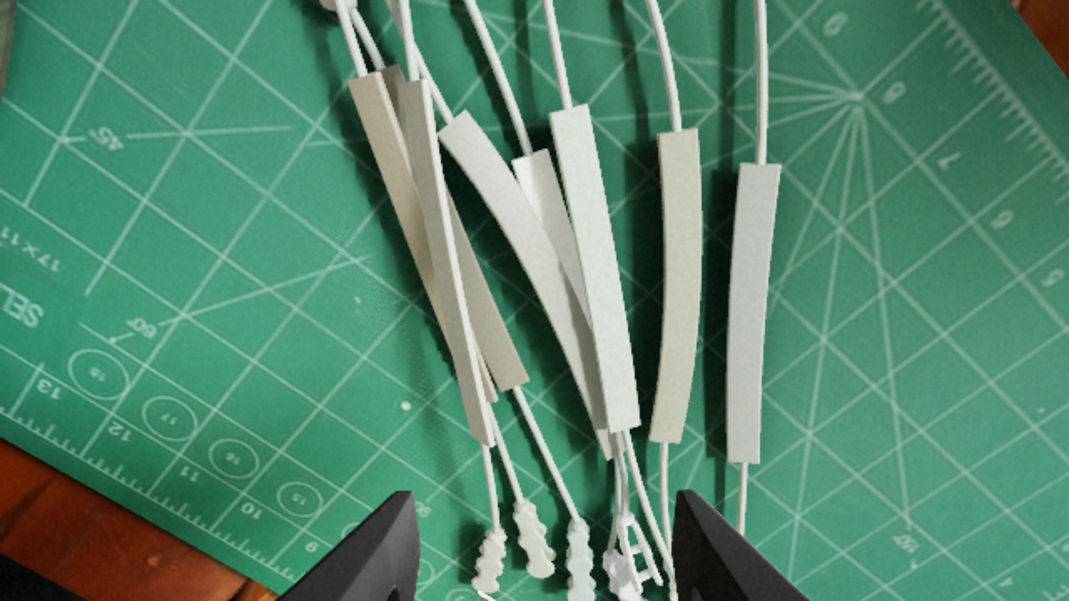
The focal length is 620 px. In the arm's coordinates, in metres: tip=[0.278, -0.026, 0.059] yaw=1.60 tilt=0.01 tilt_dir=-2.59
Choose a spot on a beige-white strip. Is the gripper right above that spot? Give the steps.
Beige-white strip: pixel (443, 246)
Going straight down, the gripper lands at: (548, 312)
Gap right in the picture ≈ -0.027 m
Gap up in the picture ≈ 0.023 m
Picture right, in the arm's axes = (cos(yaw), sin(yaw)) = (cos(1.60), sin(1.60)) = (-0.029, 1.000)
Picture up, in the arm's axes = (-sin(yaw), cos(yaw)) = (-1.000, -0.029)
Move = gap right · picture right + gap up · picture up = -0.027 · (-0.029, 1.000) + 0.023 · (-1.000, -0.029) = (-0.022, -0.028) m
Target = tip + move = (0.278, -0.026) + (-0.022, -0.028) = (0.256, -0.054) m
Length of the move = √((-0.022)² + (-0.028)²) = 0.036 m
Lined up (within 0.02 m)? 0.036 ≥ 0.02, so no
